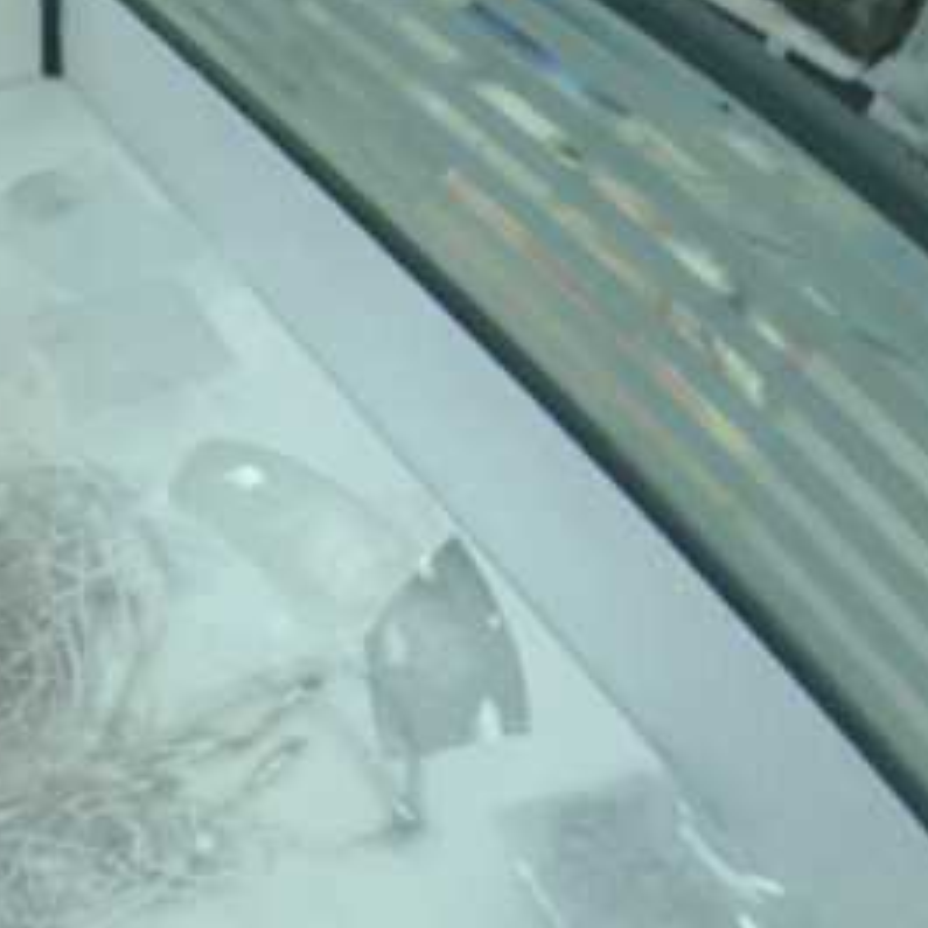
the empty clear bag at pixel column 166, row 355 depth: 0.686 m.
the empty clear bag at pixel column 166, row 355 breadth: 0.114 m.
